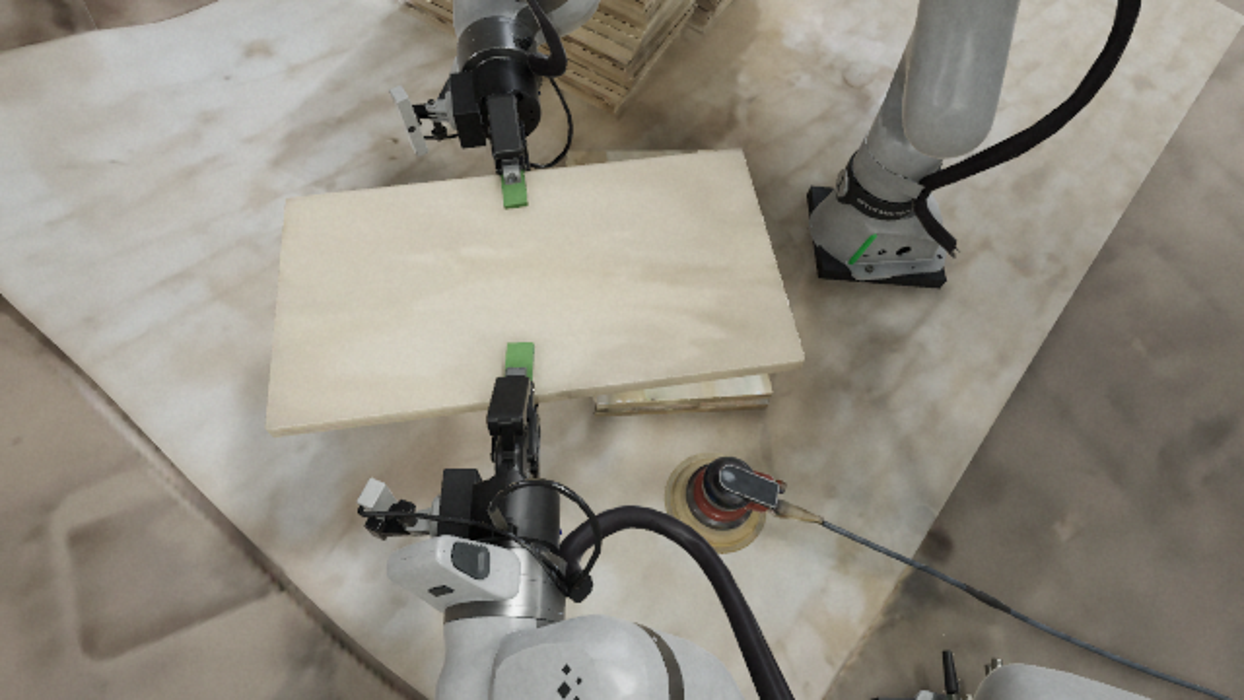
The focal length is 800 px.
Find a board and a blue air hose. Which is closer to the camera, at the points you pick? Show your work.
Board: at (661, 312), depth ~ 70.5 cm
Blue air hose: at (1038, 625), depth ~ 102.4 cm
Depths: 70.5 < 102.4
Closer: board
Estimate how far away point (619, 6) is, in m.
1.200
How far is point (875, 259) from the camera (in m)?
1.253
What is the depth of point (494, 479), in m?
0.600
